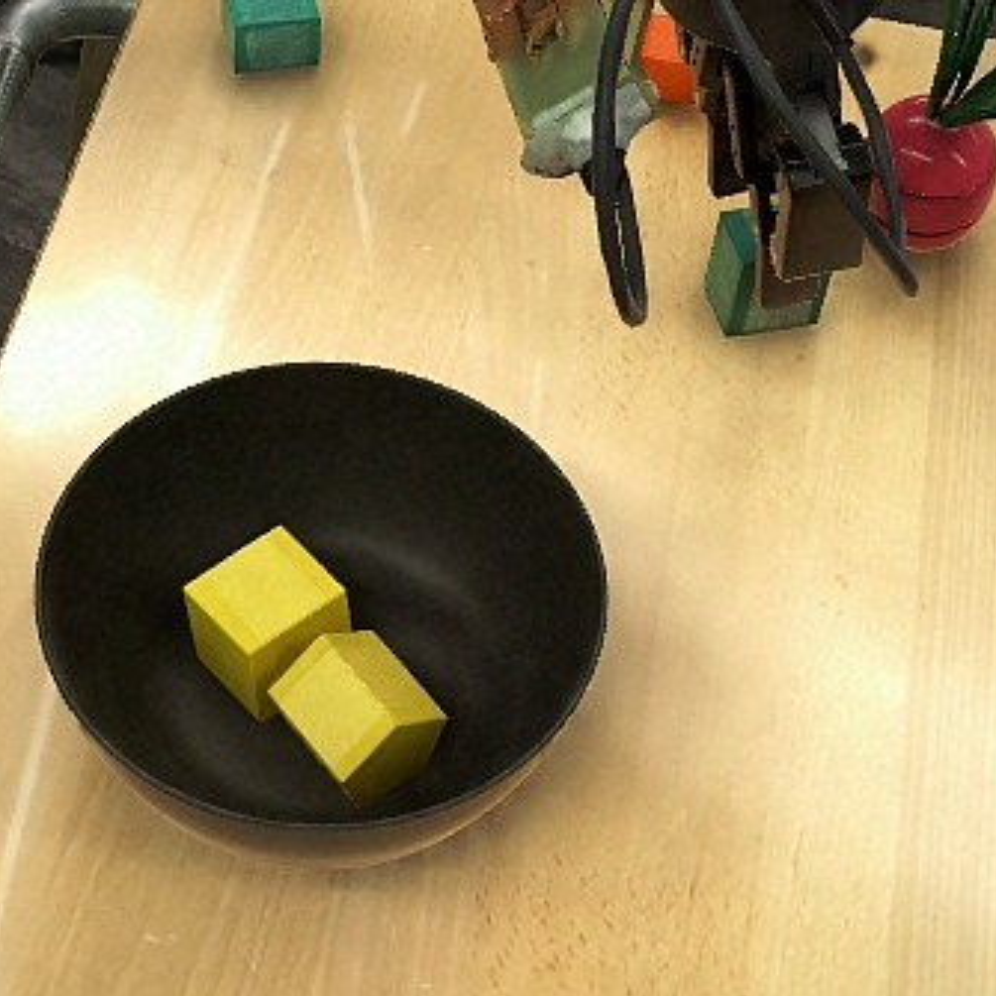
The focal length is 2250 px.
[request] Please work out how wide the yellow block seen at <346, 688> is. Give it in centimetres.
[reply] approx. 5.2 centimetres
[request] How far off is the yellow block seen at <346, 688> from whoever took this picture in centimetres?
[reply] approx. 67.9 centimetres
[request] depth of the red radish seen at <938, 176>
Give it in centimetres.
[reply] approx. 81.7 centimetres
[request] If you stretched a string from the yellow block seen at <346, 688> straight to the red radish seen at <938, 176>, how long would it be in centimetres?
[reply] approx. 30.5 centimetres
